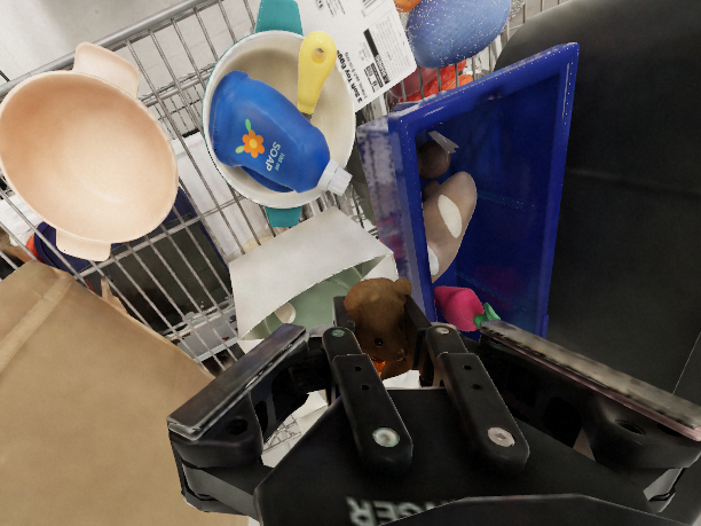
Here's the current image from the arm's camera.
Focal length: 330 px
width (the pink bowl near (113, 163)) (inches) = 4.7
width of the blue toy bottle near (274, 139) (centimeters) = 7.3
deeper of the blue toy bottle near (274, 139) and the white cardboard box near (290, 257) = white cardboard box
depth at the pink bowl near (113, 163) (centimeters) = 29.4
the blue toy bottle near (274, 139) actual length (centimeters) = 12.3
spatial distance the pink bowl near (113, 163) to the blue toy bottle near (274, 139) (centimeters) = 15.2
